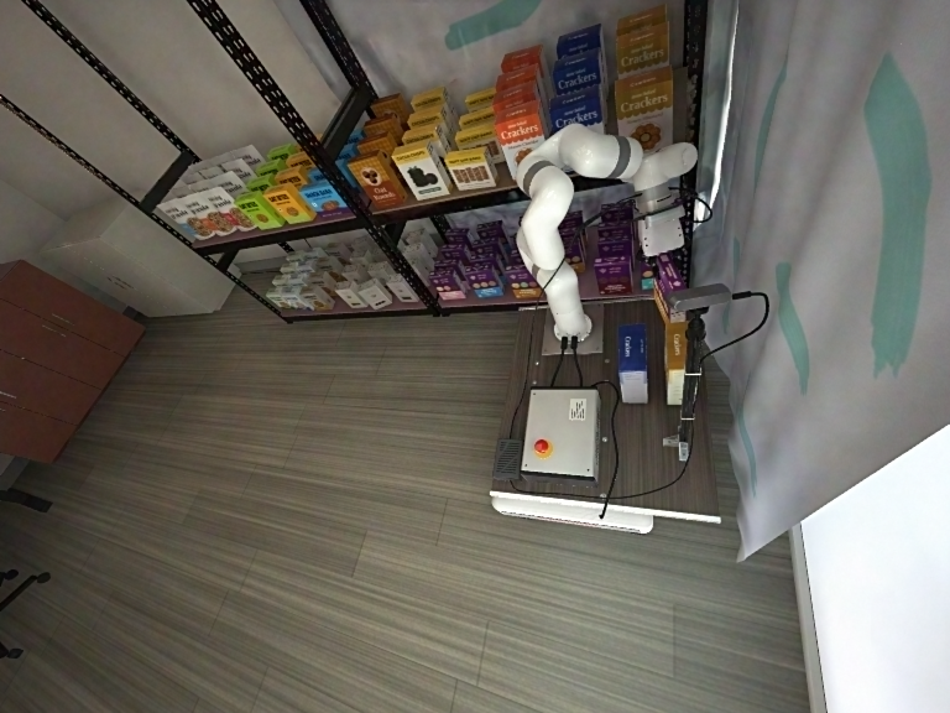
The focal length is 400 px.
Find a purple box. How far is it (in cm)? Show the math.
Location: (619, 282)
Edges: (596, 276), (631, 273)
Apparent size = sqrt((631 - 596)^2 + (276 - 273)^2) = 35 px
Physical size: about 14.0 cm
Distance from the camera = focal length * physical size / apparent size = 400 * 14.0 / 35 = 160.0 cm
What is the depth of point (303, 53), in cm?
171.4
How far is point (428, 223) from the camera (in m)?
2.433
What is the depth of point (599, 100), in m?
1.097
